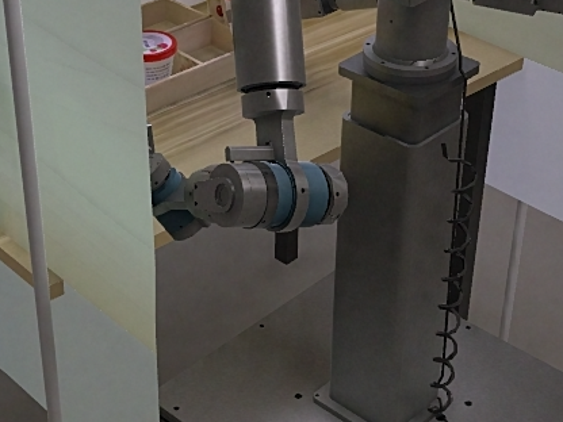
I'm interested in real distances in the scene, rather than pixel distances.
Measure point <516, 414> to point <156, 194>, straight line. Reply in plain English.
I'd say 0.88m.
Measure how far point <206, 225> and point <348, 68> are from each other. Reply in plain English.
0.36m
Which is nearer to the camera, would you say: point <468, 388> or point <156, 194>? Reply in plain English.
Point <156, 194> is the nearer one.
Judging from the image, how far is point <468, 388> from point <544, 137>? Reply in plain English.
approx 0.50m
